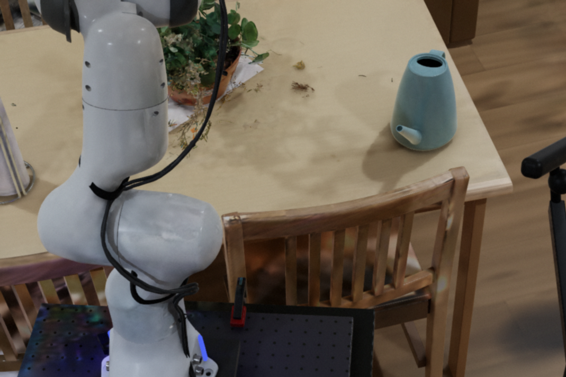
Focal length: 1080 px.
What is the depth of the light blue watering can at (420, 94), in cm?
218.2
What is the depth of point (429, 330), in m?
2.427
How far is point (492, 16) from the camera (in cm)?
374.3
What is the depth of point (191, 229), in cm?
143.9
